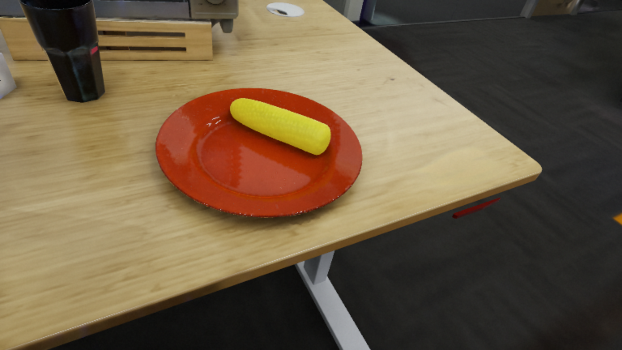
Query: Does the yellow corn at 248,108 fall at a range of less than 30 cm from the camera? Write 1 for yes and 0 for no.
Result: 0
Query: ok so the spot at pixel 428,276 and the black cup at 82,74, which one is further away from the camera in this shot
Answer in a sentence.
Result: Of the spot at pixel 428,276 and the black cup at 82,74, the camera is farther from the spot at pixel 428,276.
Query: I need the actual distance from the spot at pixel 387,129 to the black cup at 82,74, not the on-screen one. Answer in a sentence.
Result: The distance from the spot at pixel 387,129 to the black cup at 82,74 is 43.7 cm.
Query: Would you say the spot at pixel 328,310 is behind the spot at pixel 206,51, depth-wise, from the camera's view? Write 1 for yes and 0 for no.
Result: 1
